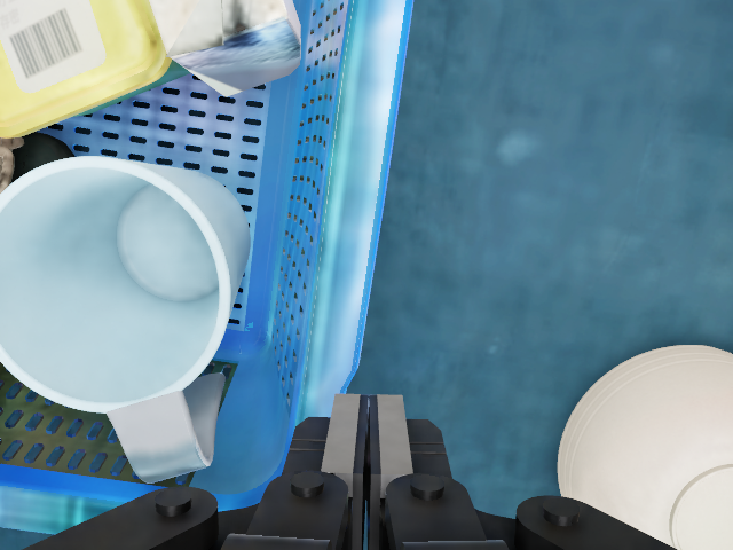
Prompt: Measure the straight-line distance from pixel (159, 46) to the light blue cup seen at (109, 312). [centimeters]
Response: 11.1 centimeters.

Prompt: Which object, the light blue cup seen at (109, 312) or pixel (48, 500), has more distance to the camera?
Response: The light blue cup seen at (109, 312).

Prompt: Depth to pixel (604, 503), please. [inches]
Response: 12.8 inches.

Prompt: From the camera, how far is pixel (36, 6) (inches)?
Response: 9.6 inches.

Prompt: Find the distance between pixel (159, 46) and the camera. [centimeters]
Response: 24.9 centimeters.

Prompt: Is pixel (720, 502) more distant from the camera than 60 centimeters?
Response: Nope.

